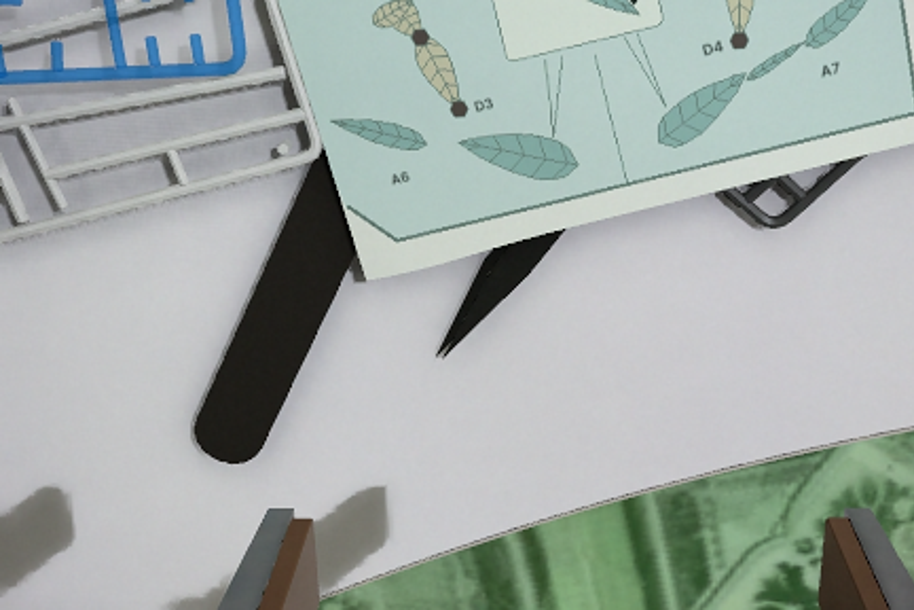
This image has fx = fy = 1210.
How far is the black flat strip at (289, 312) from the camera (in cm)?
30.7
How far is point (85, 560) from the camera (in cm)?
34.3
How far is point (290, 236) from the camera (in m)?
0.304
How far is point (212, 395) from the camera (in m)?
0.320
